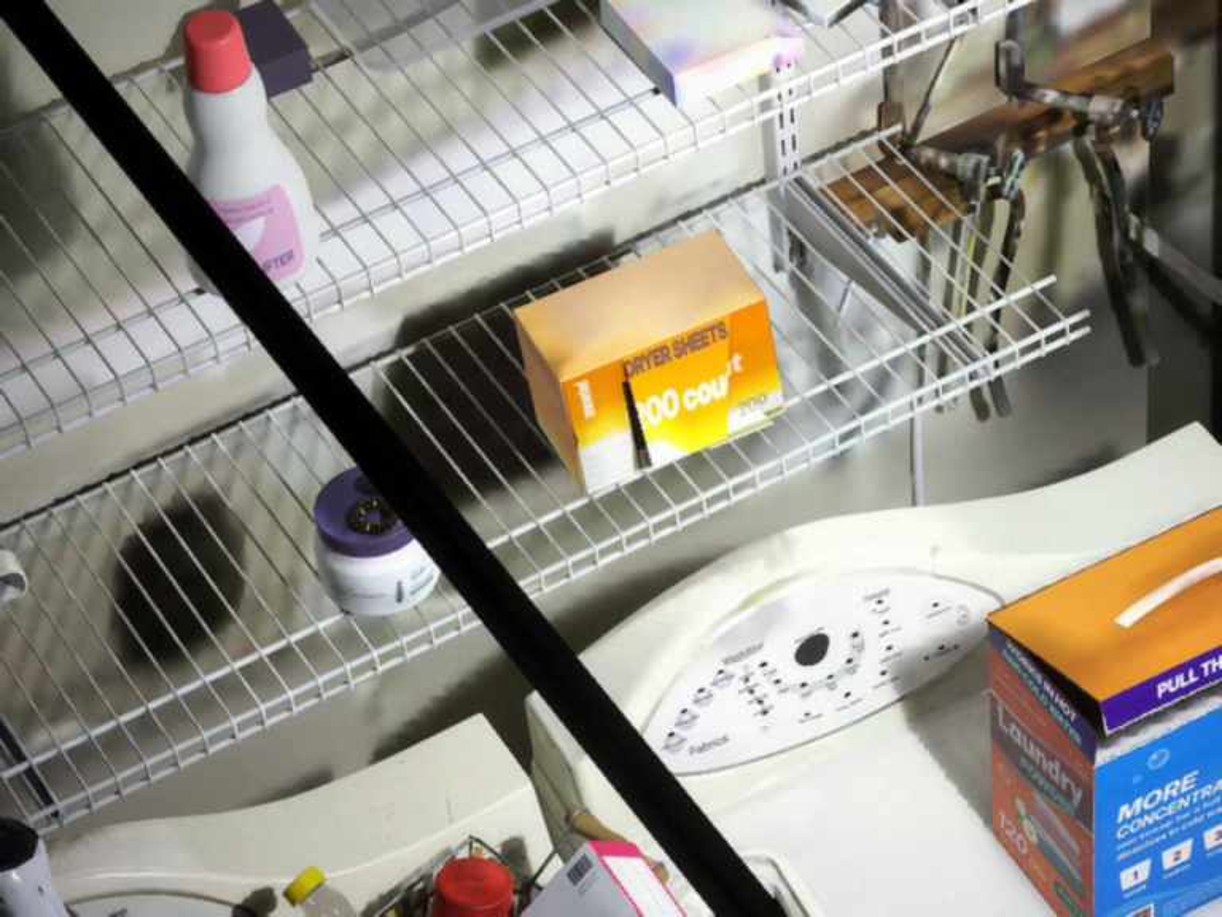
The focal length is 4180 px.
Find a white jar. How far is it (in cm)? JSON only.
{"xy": [406, 577], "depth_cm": 331.1}
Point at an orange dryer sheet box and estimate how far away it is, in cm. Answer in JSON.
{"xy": [704, 335], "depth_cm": 335.4}
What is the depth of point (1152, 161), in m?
3.99
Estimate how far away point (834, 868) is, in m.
3.51
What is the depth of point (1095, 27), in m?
3.83
